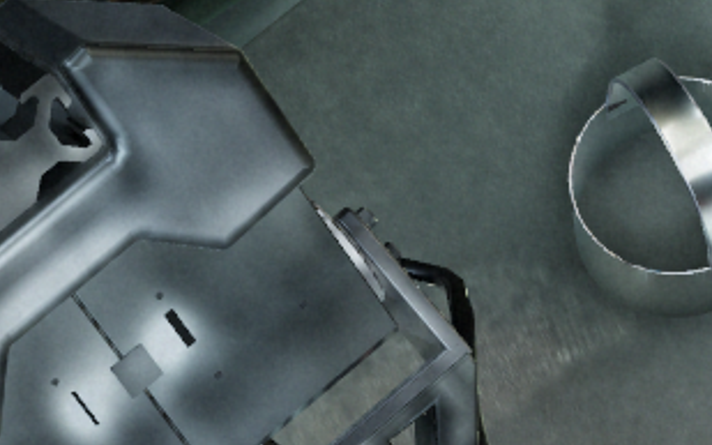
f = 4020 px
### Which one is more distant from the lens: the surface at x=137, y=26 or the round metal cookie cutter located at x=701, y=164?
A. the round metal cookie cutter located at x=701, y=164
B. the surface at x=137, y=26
A

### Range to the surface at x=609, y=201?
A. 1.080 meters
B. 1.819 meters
A

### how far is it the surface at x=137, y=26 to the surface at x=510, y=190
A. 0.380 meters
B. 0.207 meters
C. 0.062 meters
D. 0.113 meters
A

